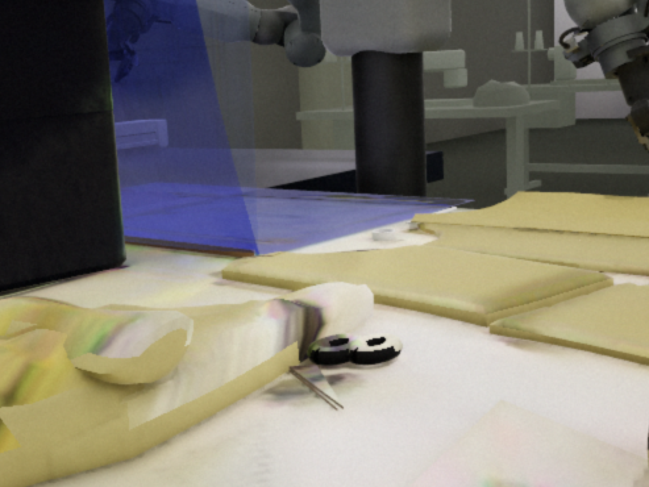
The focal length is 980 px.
What's the camera's distance to the point at [504, 458], in mm? Leave out the unit. 557
If you measured straight from the point at [53, 140] to the scissors located at [366, 352] with a ruler, what would you get, in mm? Leave out the unit. 523
Which sits in front relative to the camera, the scissors located at [366, 352] or the point at [87, 219]? scissors located at [366, 352]
What depth would a depth sensor at the camera report for the point at [53, 140], in mm? Leave out the unit. 1092
What depth does the camera see the point at [37, 278] at, in mm? Leave out the unit. 1095
i need the depth for the point at [514, 296]
Answer in mm. Leave out the unit. 883
What is the true 3D distance from the point at [428, 16] to the point at [87, 219], in mm? Leave out the unit. 804
